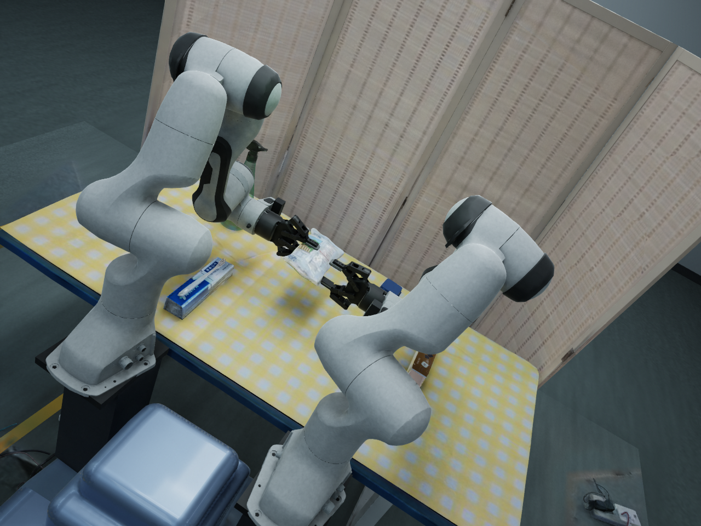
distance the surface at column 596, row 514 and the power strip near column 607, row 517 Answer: ~6 centimeters
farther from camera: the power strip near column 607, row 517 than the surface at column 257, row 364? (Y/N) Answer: Y
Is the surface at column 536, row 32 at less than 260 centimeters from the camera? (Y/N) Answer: Y
